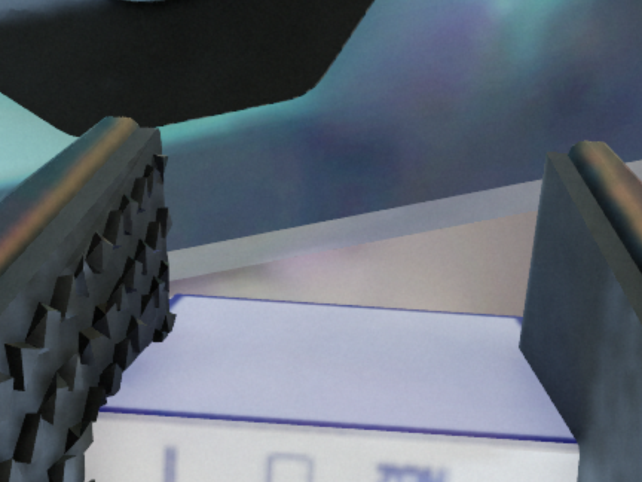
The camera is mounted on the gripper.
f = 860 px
Prompt: I want to know how far point (x=549, y=249) is from the camera.
Response: 8.1 centimeters

Prompt: Am I right that point (x=639, y=194) is closer to the camera than point (x=121, y=113), or not? Return a boolean.
Response: True

Prompt: Depth reading at point (x=294, y=0)?
Response: 85.6 centimeters

Prompt: closer to camera: point (x=118, y=52) or point (x=566, y=338)?
Response: Point (x=566, y=338)

